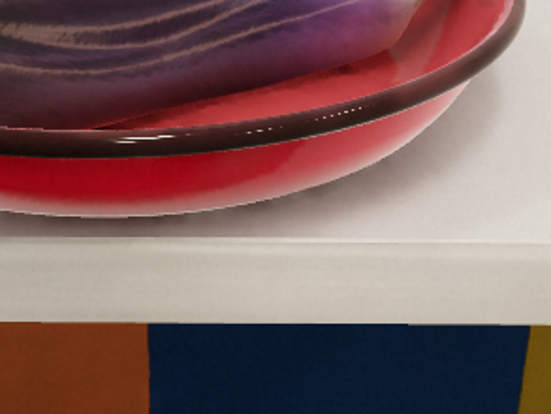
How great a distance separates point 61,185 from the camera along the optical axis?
310 millimetres

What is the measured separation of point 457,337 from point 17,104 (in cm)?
75.5

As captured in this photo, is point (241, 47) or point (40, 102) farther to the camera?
point (241, 47)

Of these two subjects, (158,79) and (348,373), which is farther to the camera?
(348,373)

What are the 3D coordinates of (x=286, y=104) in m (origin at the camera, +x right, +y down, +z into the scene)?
(0.003, -0.030, 0.393)

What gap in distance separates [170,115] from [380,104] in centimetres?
8.6

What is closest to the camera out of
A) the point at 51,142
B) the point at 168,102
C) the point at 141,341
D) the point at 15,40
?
the point at 51,142

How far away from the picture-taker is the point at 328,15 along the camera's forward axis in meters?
0.394

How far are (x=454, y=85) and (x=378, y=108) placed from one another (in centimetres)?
2.8

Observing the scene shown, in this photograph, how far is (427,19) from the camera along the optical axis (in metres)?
0.437

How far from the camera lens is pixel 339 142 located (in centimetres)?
32.6

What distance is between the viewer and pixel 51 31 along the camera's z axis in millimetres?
351

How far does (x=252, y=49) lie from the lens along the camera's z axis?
0.384 m

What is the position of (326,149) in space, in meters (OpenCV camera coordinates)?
(0.012, -0.014, 0.325)

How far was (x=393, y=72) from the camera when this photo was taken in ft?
1.377

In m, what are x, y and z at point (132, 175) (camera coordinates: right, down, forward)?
(-0.034, -0.007, 0.309)

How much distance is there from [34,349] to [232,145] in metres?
0.780

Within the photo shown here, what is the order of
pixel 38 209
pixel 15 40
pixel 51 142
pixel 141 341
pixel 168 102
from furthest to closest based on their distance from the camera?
pixel 141 341 > pixel 168 102 > pixel 15 40 > pixel 38 209 > pixel 51 142

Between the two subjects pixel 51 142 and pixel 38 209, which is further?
pixel 38 209

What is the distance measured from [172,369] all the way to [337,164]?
747 mm

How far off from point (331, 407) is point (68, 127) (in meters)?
0.756

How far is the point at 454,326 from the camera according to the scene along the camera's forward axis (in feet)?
3.446

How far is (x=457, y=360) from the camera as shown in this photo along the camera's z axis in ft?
3.497
